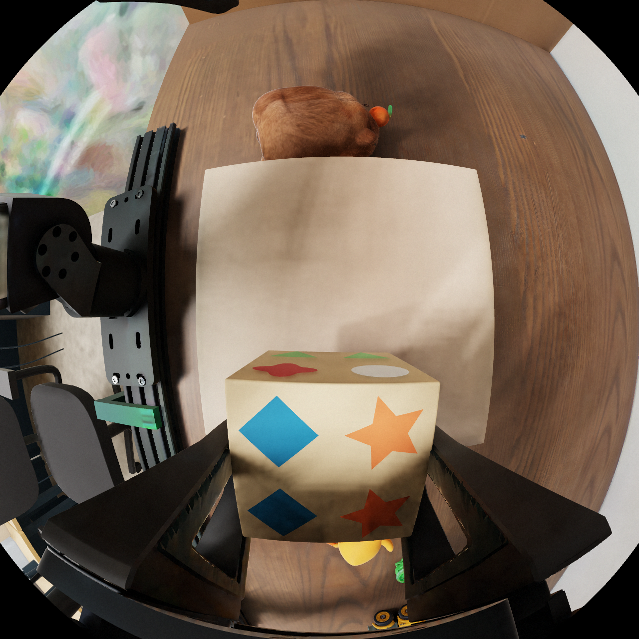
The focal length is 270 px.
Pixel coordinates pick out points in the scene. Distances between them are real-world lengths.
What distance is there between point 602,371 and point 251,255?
47.8 centimetres

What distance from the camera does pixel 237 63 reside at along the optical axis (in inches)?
9.60

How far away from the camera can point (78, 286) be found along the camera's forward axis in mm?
125

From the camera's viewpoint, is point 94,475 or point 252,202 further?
point 94,475

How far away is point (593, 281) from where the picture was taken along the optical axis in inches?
9.14

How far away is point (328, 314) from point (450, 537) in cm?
35.3

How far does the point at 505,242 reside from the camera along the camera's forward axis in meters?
0.237

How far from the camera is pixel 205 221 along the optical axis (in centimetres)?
14.5

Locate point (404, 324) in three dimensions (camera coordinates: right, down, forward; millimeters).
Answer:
(46, 3, 142)

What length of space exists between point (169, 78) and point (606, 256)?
2.366 ft

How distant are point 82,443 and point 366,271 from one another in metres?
0.942

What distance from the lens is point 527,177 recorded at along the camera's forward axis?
0.234 m

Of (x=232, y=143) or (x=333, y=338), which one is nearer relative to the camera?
(x=333, y=338)

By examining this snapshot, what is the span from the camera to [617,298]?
0.230 metres

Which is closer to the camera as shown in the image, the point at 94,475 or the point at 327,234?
the point at 327,234

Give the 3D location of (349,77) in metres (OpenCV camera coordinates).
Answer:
(0.037, -0.305, 0.240)

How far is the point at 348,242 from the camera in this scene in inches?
5.60
